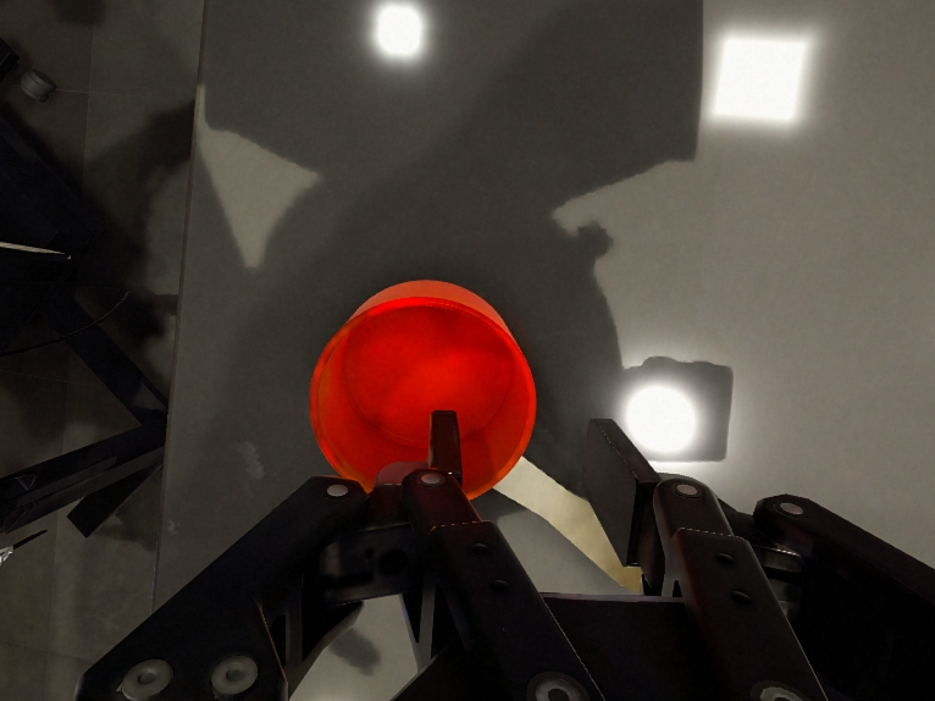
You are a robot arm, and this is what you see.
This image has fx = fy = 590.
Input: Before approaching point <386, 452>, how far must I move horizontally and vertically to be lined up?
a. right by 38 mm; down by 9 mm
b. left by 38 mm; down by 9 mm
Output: b
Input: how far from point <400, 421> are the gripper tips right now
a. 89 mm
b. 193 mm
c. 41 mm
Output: c
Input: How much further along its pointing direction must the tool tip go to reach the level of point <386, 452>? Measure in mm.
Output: 13 mm.
